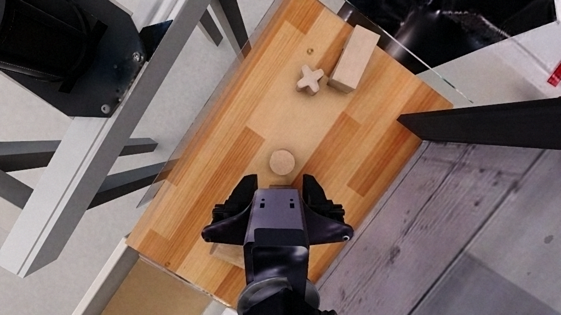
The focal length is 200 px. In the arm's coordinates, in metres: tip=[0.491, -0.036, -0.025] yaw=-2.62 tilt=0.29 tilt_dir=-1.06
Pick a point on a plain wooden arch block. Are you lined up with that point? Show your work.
Plain wooden arch block: at (358, 43)
Spot straight below the gripper: (278, 173)
Gap right in the image ≈ 0.084 m
Gap up in the image ≈ 0.144 m
Image right, in the arm's axes = (cos(yaw), sin(yaw)) = (cos(-2.62), sin(-2.62)) = (-0.867, -0.498)
Image up, in the arm's axes = (-sin(yaw), cos(yaw)) = (0.498, -0.867)
Move = gap right × image right + gap up × image up = 0.084 × (-0.867, -0.498) + 0.144 × (0.498, -0.867) = (-0.001, -0.167) m
Target = tip + move = (0.491, -0.036) + (-0.001, -0.167) = (0.490, -0.203) m
Length of the move = √((-0.001)² + (-0.167)²) = 0.167 m
Lined up (within 0.02 m)? 0.167 ≥ 0.02, so no
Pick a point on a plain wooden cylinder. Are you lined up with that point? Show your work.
Plain wooden cylinder: at (282, 161)
Spot straight below the gripper: (278, 173)
Gap right in the image ≈ 0.004 m
Gap up in the image ≈ 0.019 m
Image right, in the arm's axes = (cos(yaw), sin(yaw)) = (cos(-2.62), sin(-2.62)) = (-0.867, -0.498)
Image up, in the arm's axes = (-sin(yaw), cos(yaw)) = (0.498, -0.867)
Move = gap right × image right + gap up × image up = 0.004 × (-0.867, -0.498) + 0.019 × (0.498, -0.867) = (0.006, -0.018) m
Target = tip + move = (0.491, -0.036) + (0.006, -0.018) = (0.497, -0.054) m
Length of the move = √(0.006² + (-0.018)²) = 0.019 m
Lined up (within 0.02 m)? 0.019 < 0.02, so yes
